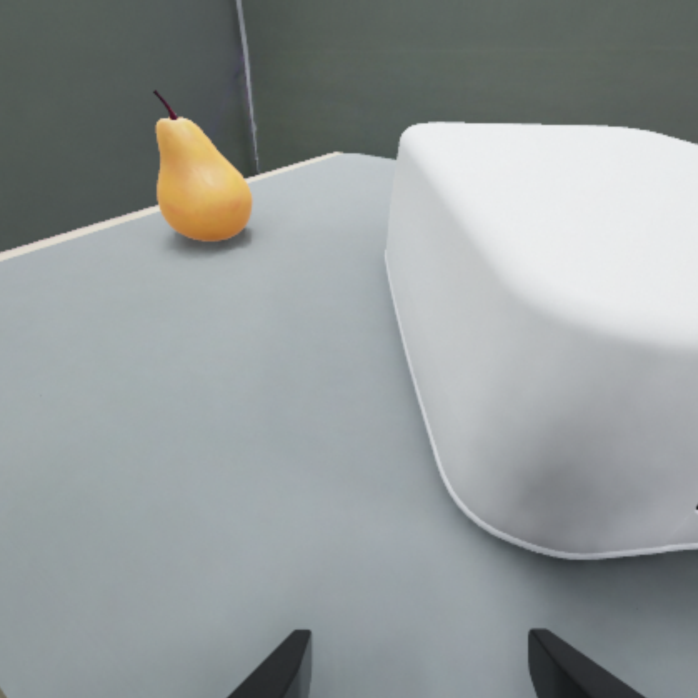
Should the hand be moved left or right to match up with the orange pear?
left

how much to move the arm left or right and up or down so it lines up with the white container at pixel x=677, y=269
right 71 mm and up 92 mm

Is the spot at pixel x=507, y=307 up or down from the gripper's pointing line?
up

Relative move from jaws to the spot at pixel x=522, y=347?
right 30 mm, up 71 mm and forward 15 mm

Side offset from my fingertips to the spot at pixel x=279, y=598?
left 40 mm

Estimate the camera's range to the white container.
roughly 107 mm

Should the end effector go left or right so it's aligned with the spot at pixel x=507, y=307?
right

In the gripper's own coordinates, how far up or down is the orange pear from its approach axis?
up 207 mm

